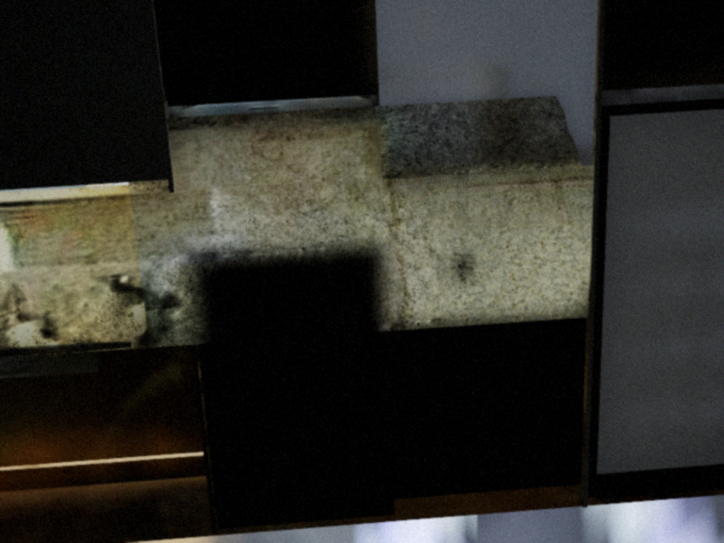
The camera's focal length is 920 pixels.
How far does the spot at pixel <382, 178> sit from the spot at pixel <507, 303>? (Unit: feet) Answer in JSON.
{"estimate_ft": 2.4}
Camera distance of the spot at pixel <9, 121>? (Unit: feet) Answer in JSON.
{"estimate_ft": 10.8}
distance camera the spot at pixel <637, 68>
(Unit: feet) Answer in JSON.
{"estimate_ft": 11.3}
